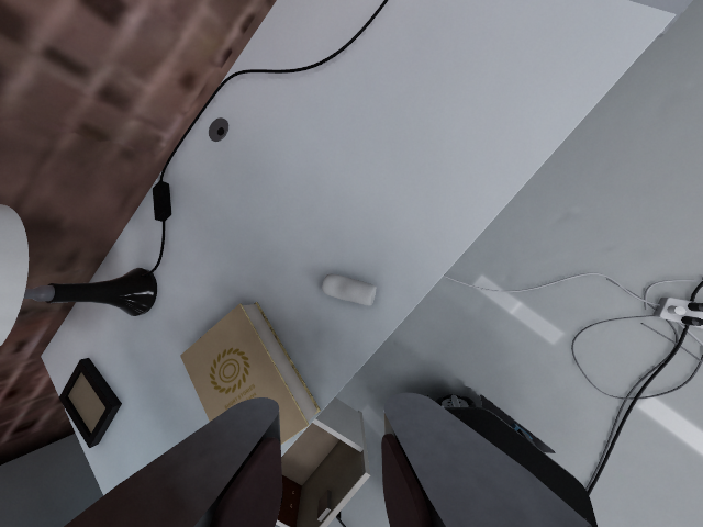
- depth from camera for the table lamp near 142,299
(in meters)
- 0.468 metres
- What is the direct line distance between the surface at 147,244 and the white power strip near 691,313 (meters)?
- 1.638 metres
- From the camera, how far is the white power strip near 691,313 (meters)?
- 0.754 metres
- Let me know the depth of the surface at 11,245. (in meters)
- 0.285 metres
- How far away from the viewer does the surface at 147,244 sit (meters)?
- 0.509 metres
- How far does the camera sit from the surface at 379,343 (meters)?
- 0.344 metres
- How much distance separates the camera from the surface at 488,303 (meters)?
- 0.947 metres
